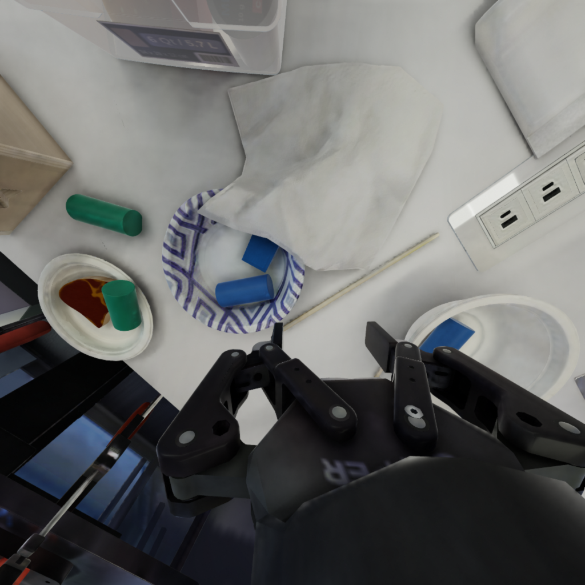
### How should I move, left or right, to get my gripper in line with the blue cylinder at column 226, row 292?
left

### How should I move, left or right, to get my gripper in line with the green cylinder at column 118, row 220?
left

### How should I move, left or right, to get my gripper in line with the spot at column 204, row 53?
left

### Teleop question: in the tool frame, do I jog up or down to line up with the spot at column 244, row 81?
Up.

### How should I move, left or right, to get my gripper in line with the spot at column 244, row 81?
left

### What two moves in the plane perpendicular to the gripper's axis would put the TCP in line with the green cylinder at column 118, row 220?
Left: 20.5 centimeters, up: 9.0 centimeters.

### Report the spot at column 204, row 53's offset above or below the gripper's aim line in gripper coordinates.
Up: 21.1 centimeters.

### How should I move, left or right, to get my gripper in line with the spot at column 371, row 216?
right

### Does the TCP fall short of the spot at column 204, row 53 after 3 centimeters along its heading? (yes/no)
Yes.

